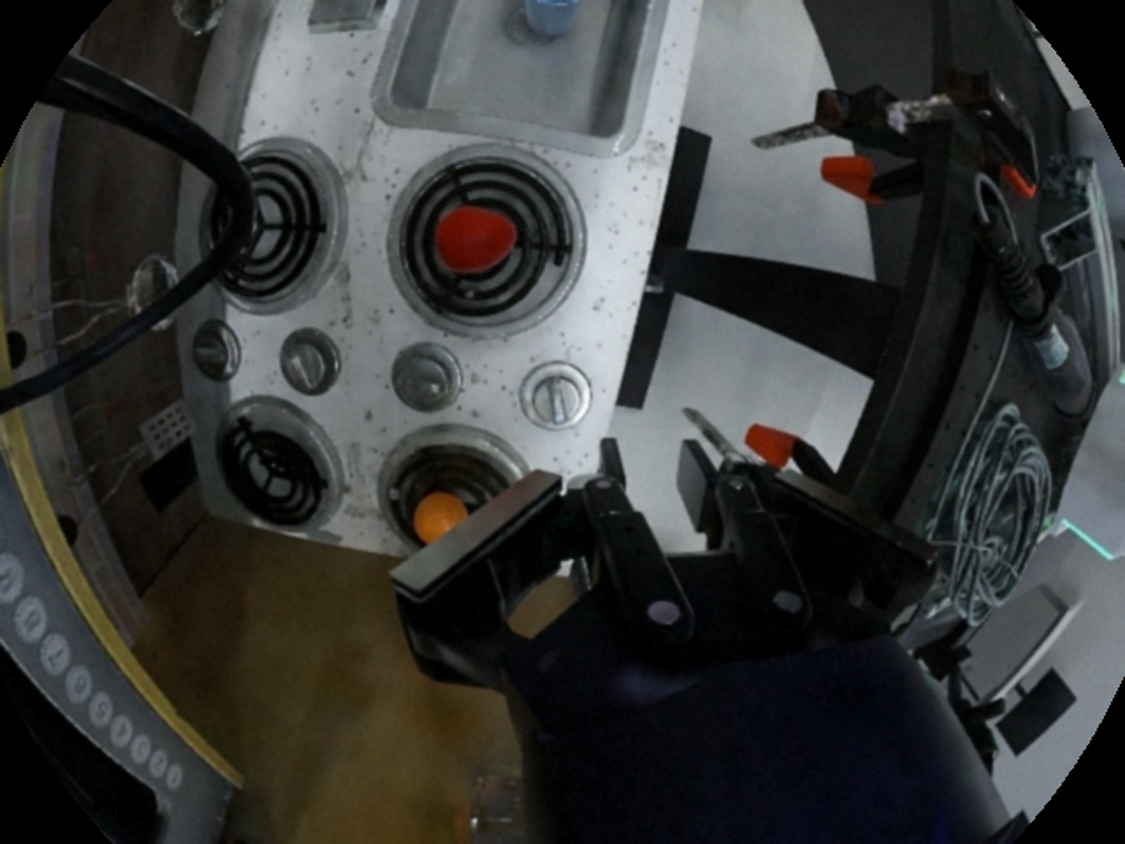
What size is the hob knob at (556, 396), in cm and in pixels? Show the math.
Actual size ~ 3.5 cm
Edges: (556, 376), (556, 425)
Size in the image = 425 - 376 = 49 px
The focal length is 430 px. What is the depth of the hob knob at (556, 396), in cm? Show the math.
Distance = focal length * actual size / size in the image = 430 * 3.5 / 49 = 30.7 cm
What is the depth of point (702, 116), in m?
0.691
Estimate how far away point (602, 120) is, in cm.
26.9
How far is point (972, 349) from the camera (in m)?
0.157
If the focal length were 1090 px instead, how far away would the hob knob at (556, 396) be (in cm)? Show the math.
Distance = focal length * actual size / size in the image = 1090 * 3.5 / 49 = 77.9 cm
